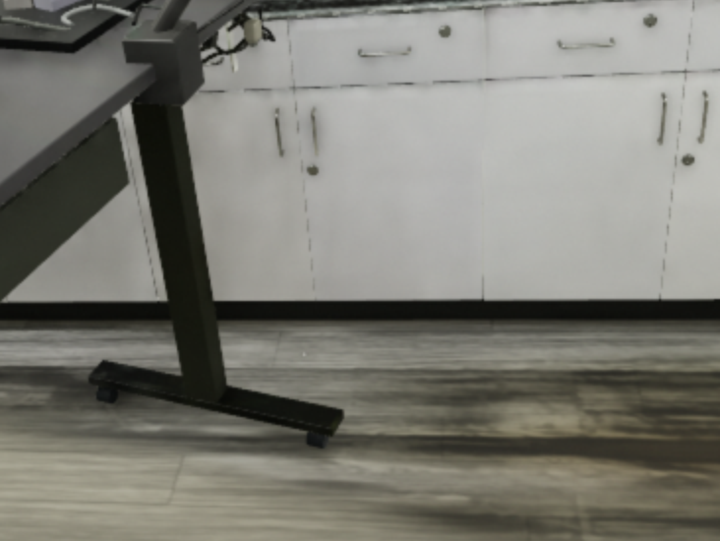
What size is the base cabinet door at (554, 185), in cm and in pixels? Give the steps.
Real size ≈ 39.7 cm
Endpoints: (484, 185), (672, 185)
Size in the image = 672 - 484 = 188 px
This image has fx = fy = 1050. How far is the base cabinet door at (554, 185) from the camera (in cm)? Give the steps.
Depth = focal length × real size / size in the image = 1050 × 39.7 / 188 = 221.7 cm
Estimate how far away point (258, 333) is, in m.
2.657
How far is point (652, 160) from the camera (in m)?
2.224
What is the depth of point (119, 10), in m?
1.549
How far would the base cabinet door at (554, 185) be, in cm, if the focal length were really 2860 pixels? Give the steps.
Depth = focal length × real size / size in the image = 2860 × 39.7 / 188 = 603.9 cm
